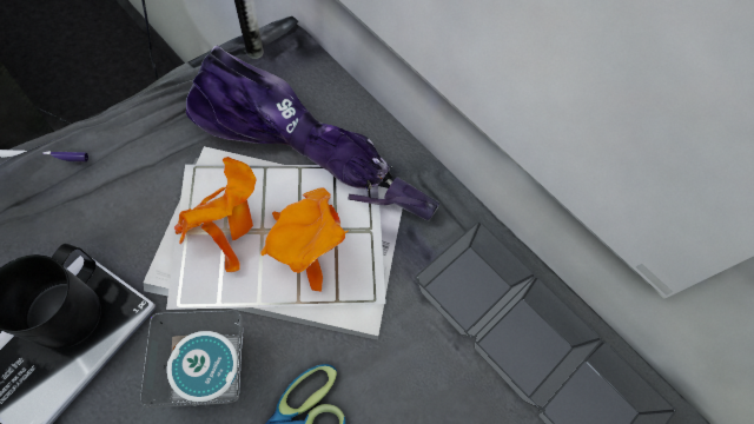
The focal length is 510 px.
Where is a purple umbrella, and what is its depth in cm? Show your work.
Location: (237, 106)
Edges: (193, 78), (438, 206)
Span in pixels = √((438 − 193)² + (206 − 78)²) = 276 px
True span ≈ 38.5 cm
Distance from the camera = focal length × true span / span in pixels = 510 × 38.5 / 276 = 71.1 cm
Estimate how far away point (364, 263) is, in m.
0.701
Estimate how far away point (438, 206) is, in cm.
75.8
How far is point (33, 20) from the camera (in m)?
1.736
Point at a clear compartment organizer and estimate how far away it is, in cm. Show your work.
Location: (573, 378)
Edges: (508, 384), (576, 313)
Span in pixels = √((576 − 508)² + (384 − 313)²) = 98 px
True span ≈ 12.7 cm
Distance from the camera = focal length × true span / span in pixels = 510 × 12.7 / 98 = 66.1 cm
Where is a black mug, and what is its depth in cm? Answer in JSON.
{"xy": [68, 307], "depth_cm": 53.6}
